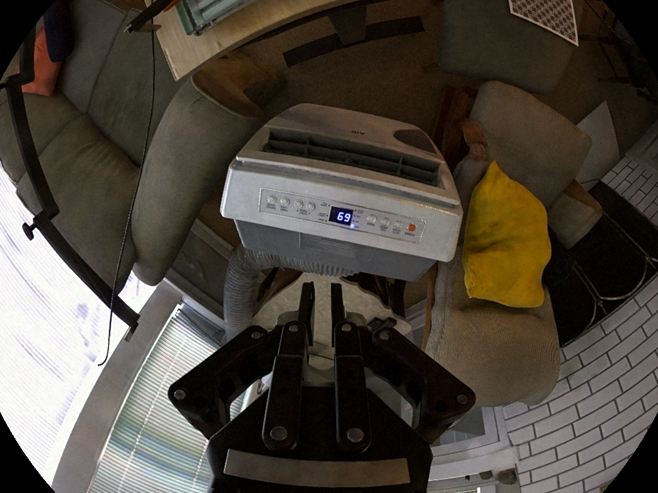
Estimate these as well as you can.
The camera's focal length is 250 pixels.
Prompt: The spot at [243, 326] to the yellow pillow at [494, 273], how far in centimetres? A rough figure will do.
Response: 97 centimeters

Prompt: Which is nearest the camera out of the spot at [164, 315] and the yellow pillow at [494, 273]?
Response: The yellow pillow at [494, 273]

Prompt: Distance of the spot at [243, 326] from the lens in centimetres? A rough figure will do.
Response: 103 centimeters

